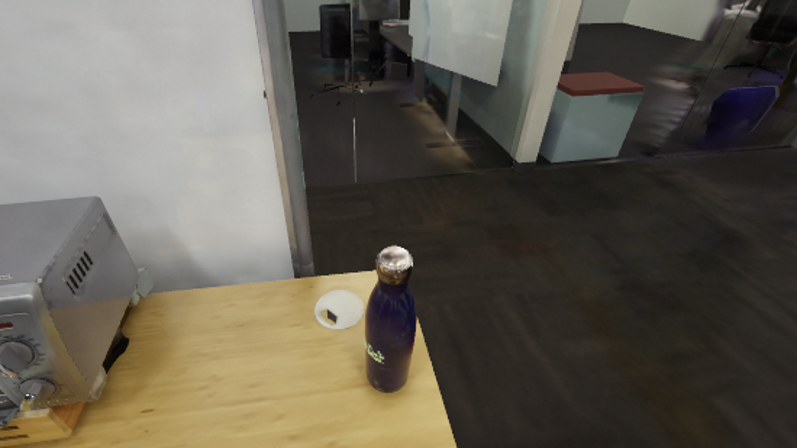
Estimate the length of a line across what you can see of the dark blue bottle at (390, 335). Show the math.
Real size ≈ 6.8 cm
Endpoints: (363, 334), (414, 337)
Apparent size = √((414 − 363)² + (337 − 334)²) = 51 px
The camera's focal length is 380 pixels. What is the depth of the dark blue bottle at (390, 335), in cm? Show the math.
Distance from the camera = focal length × real size / apparent size = 380 × 6.8 / 51 = 50.7 cm
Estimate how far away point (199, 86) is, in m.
0.602
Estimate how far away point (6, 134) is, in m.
0.590
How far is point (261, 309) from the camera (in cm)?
70.5
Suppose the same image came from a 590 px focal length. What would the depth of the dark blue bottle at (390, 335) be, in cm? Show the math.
Distance from the camera = focal length × real size / apparent size = 590 × 6.8 / 51 = 78.7 cm
